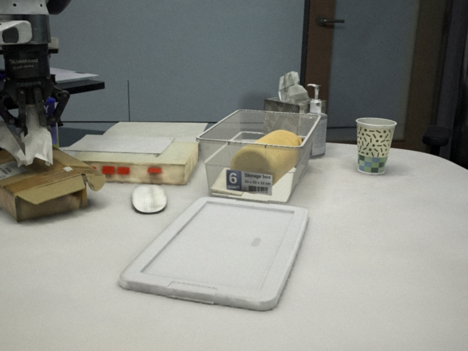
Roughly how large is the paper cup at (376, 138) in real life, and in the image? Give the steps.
Physical size ≈ 13.4 cm
Opposite edges: (376, 117), (376, 174)
Size in pixels = 174 - 117 = 57 px
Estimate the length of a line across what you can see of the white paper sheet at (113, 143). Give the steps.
Physical size ≈ 21.6 cm
Opposite edges: (75, 142), (168, 145)
Size in pixels = √((168 - 75)² + (145 - 142)²) = 93 px
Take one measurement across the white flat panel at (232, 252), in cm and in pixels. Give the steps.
Physical size ≈ 20.9 cm
Opposite edges: (150, 242), (294, 260)
Size in pixels = √((294 - 150)² + (260 - 242)²) = 145 px
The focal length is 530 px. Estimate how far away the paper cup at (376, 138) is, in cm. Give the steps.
Depth = focal length × physical size / size in pixels = 530 × 13.4 / 57 = 124.6 cm
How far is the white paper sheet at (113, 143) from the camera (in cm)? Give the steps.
Depth = focal length × physical size / size in pixels = 530 × 21.6 / 93 = 123.1 cm
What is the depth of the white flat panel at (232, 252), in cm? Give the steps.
Depth = focal length × physical size / size in pixels = 530 × 20.9 / 145 = 76.4 cm
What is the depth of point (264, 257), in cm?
74.8
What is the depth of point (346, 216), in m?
0.930
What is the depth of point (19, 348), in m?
0.549
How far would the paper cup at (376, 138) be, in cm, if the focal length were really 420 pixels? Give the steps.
Depth = focal length × physical size / size in pixels = 420 × 13.4 / 57 = 98.7 cm
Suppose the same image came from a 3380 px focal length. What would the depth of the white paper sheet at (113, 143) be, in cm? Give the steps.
Depth = focal length × physical size / size in pixels = 3380 × 21.6 / 93 = 785.0 cm
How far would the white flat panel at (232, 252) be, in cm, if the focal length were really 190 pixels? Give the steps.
Depth = focal length × physical size / size in pixels = 190 × 20.9 / 145 = 27.4 cm
